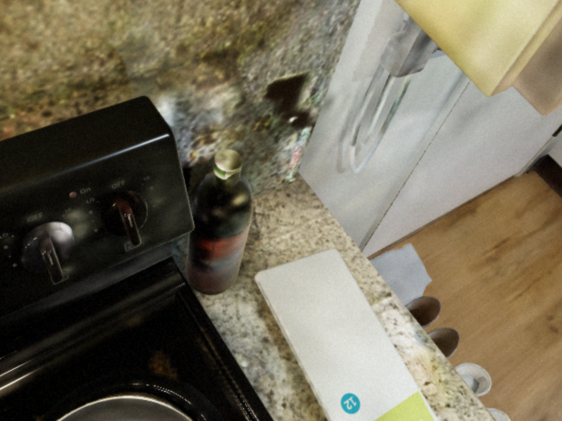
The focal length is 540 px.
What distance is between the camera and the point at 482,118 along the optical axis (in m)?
1.384

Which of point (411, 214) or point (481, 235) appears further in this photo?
point (481, 235)

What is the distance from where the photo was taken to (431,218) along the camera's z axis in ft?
6.411

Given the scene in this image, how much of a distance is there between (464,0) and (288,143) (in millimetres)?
589

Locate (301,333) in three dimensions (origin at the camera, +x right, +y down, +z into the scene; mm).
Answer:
(26, 160, 692)

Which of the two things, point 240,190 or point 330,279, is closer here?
point 240,190

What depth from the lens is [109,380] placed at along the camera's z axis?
0.628m

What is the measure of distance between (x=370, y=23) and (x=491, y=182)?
58.70 inches

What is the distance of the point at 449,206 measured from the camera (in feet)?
6.476

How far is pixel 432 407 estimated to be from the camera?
2.432 feet

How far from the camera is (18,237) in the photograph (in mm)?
453

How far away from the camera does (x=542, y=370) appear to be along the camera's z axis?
69.35 inches

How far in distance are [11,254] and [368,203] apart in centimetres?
103.8

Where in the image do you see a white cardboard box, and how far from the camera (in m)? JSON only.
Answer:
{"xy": [314, 328], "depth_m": 0.700}

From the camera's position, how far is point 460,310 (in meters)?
1.829

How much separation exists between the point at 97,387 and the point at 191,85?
0.362 metres

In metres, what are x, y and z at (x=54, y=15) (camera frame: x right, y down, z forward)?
(-0.174, -0.150, 0.412)

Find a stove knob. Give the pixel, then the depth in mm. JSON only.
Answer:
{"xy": [31, 249], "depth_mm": 451}

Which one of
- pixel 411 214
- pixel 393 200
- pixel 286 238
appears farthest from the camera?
pixel 411 214

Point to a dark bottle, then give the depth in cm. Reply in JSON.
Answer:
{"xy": [230, 210], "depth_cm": 61.9}
